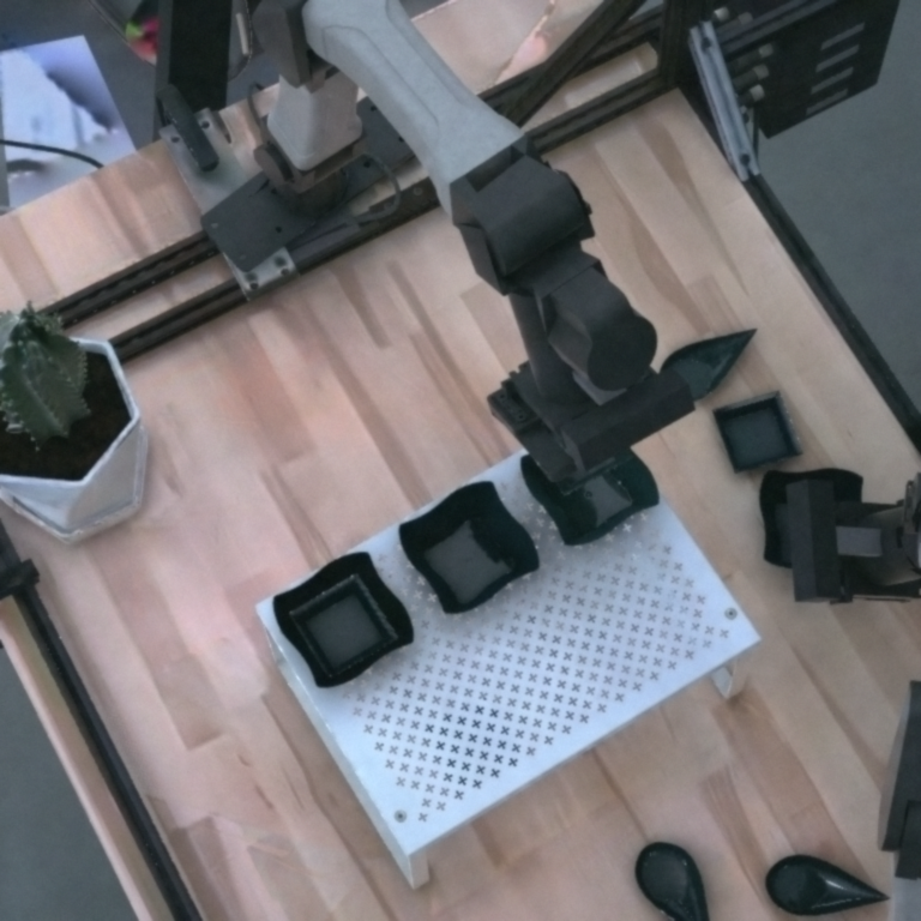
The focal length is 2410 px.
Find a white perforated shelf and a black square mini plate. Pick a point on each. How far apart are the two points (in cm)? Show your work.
White perforated shelf: at (384, 801), depth ≈ 180.6 cm
Black square mini plate: at (759, 431), depth ≈ 206.8 cm
Difference in the image plane ≈ 42.2 cm
Depth difference = 206.8 − 180.6 = 26.2 cm
Straight-line distance = √(difference in the image plane² + depth difference²) = √(42.2² + 26.2²) = 49.7 cm
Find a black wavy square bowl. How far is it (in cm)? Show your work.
Position in the image: (479, 565)
Opposite edges: (422, 576), (514, 518)
Size in pixels = √((514 − 422)² + (576 − 518)²) = 109 px
Actual size ≈ 8.4 cm
Depth = focal length × actual size ÷ size in pixels = 2410 × 8.4 ÷ 109 = 185.7 cm
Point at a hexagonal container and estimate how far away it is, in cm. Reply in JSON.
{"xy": [66, 539], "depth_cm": 202.1}
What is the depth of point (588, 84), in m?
2.197
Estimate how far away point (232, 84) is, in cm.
303.6
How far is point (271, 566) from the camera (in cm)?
203.7
